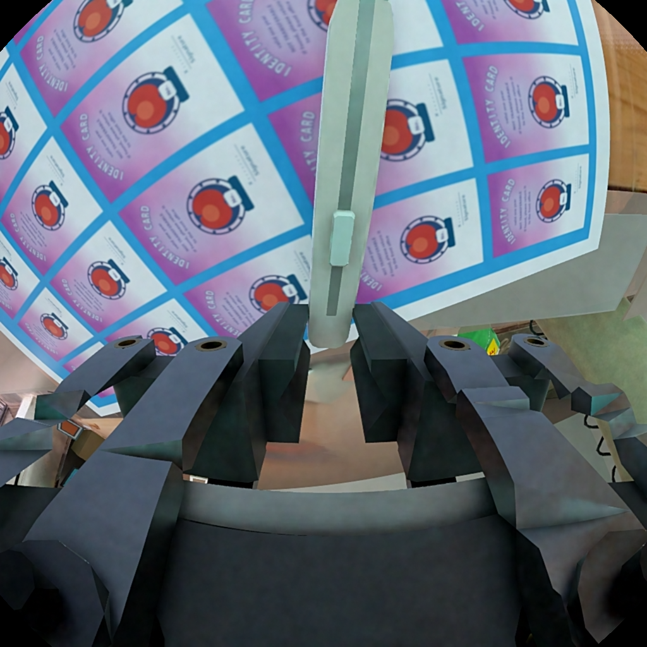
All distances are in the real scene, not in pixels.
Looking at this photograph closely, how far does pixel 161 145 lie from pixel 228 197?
1.56 inches

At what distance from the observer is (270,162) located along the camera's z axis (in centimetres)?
10.7

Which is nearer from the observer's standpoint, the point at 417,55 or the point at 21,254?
the point at 417,55

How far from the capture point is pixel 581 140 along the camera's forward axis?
91 mm

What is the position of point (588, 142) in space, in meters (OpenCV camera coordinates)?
(0.148, -0.101, 0.091)

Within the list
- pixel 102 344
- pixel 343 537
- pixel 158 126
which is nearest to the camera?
pixel 343 537

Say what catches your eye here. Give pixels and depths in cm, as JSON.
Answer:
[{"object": "white cutter knife", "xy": [371, 31], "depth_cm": 4.2}]

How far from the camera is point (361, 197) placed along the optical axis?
0.07 metres

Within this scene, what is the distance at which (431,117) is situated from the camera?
0.311 feet

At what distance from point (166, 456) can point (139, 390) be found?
0.101ft

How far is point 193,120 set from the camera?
8.9 cm

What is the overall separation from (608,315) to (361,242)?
420mm

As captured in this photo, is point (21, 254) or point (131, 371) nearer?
point (131, 371)

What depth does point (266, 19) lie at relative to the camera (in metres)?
0.06

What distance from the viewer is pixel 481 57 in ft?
0.24

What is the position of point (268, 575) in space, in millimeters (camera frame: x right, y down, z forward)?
(-4, 18, 15)

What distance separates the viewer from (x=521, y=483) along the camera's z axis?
17mm
